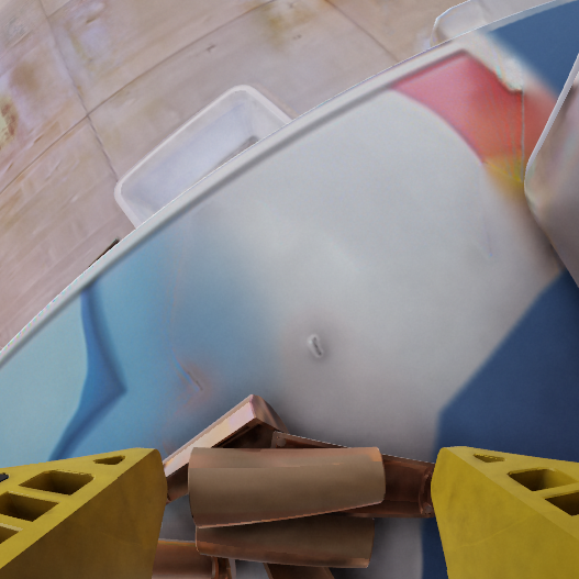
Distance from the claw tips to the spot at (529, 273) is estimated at 9.0 cm.
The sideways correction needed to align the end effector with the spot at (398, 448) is 2.9 cm to the right.
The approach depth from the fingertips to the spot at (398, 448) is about 2.0 cm.
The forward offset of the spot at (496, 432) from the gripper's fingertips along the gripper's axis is 1.8 cm.
